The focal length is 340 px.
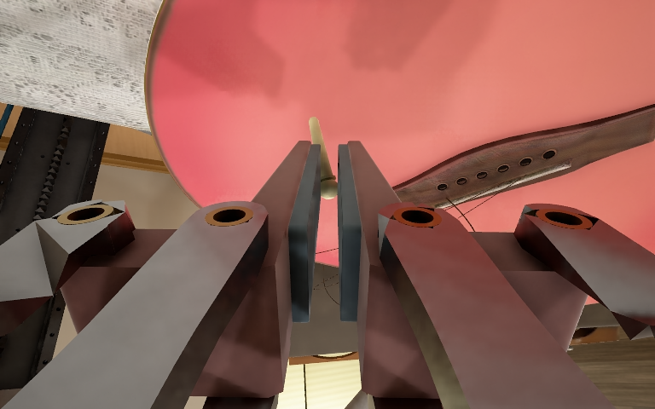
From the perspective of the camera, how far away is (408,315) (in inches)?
1.23

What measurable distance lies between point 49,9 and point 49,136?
551 millimetres

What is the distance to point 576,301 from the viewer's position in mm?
41

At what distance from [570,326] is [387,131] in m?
0.144

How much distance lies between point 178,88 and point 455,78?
0.422 feet

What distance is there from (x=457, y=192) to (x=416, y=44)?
98mm

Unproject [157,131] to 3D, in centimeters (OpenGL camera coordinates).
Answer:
(-9.3, 4.0, -18.3)

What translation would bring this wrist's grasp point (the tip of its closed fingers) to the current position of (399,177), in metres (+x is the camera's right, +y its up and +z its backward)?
(0.044, 0.007, -0.098)

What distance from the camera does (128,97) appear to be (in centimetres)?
32.7

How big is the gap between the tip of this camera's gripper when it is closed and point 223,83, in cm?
8.3

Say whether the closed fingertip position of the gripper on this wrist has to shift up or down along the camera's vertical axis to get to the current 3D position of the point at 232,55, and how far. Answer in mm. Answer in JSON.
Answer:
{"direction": "up", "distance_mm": 55}

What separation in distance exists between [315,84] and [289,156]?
0.079m

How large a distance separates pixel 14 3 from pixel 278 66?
235mm

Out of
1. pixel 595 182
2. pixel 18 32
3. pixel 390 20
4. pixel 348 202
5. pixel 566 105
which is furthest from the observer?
pixel 18 32

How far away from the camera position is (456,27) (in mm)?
132

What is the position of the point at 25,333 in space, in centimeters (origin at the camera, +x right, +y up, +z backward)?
(-49.2, -21.0, -54.5)

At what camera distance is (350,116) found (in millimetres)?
169

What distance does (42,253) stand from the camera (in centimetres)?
3.7

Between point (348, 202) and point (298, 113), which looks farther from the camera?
point (298, 113)

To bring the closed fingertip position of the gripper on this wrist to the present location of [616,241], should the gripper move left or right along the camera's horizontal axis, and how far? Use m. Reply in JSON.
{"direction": "right", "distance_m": 0.032}

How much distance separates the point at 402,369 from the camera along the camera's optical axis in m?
0.046

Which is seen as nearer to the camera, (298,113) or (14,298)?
(14,298)

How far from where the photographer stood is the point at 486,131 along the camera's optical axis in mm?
175

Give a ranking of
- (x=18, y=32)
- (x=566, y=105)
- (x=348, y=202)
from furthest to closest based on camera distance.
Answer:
(x=18, y=32)
(x=566, y=105)
(x=348, y=202)

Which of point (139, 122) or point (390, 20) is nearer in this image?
point (390, 20)

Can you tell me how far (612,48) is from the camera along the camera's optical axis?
0.452 feet

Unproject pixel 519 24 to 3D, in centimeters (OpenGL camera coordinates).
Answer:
(7.5, 7.0, -13.1)
